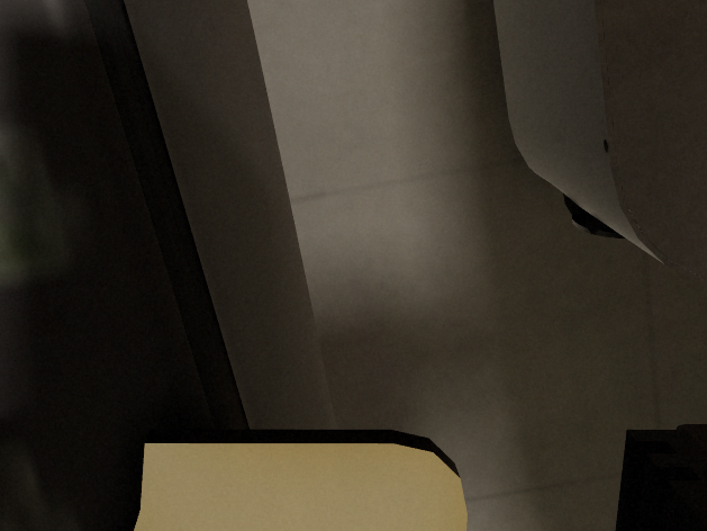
Question: I'm wondering how far the point at (630, 354) is from the point at (663, 81). Answer in mm.
Answer: 424 mm

Question: Is the point at (663, 81) less than 1100 mm away from where the picture was taken? Answer yes or no.
Answer: Yes

Question: Answer this for the image: the point at (630, 354) closer to the camera than the point at (165, 173)? Answer yes or no.
Answer: No

Question: which one is more distant the point at (8, 214) or the point at (505, 145)
Answer: The point at (505, 145)

Question: Check whether the distance from the camera to the point at (621, 404) exceeds 2000 mm. Answer yes or no.
Answer: No

Question: From where this photo was taken, how far away is the point at (496, 192)? Answer in mm.
Answer: 854 mm

Question: How far is the point at (165, 173) located from the point at (8, 214)? Answer in mm.
Answer: 13 mm

